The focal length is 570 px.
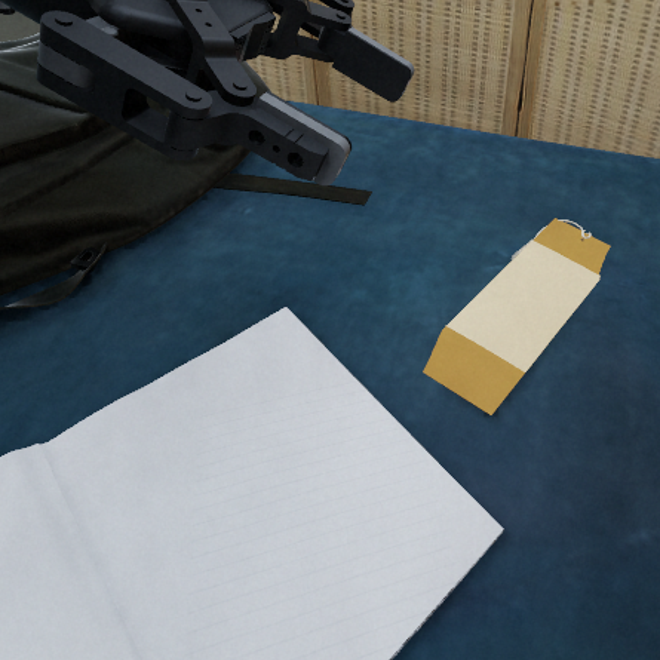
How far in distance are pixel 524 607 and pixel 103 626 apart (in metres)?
0.19

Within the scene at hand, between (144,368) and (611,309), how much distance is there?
0.33 meters

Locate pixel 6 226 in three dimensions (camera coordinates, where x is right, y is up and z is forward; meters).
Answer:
(-0.224, 0.090, 0.480)

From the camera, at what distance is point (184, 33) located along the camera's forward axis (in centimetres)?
21.5

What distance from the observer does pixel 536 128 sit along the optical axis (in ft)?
3.49

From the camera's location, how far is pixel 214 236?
524mm

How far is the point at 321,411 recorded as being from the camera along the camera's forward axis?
393 mm

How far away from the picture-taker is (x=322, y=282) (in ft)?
1.56

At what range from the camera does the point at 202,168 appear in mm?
556

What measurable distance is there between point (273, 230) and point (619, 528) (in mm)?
347

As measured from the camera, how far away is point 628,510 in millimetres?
331

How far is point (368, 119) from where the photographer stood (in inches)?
25.82

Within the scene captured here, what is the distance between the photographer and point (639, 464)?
34.5cm

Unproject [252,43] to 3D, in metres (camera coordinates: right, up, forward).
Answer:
(-0.034, 0.127, 0.241)

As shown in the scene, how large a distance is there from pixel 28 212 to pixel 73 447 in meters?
0.19

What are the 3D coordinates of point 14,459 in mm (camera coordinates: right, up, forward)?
(-158, -54, 394)
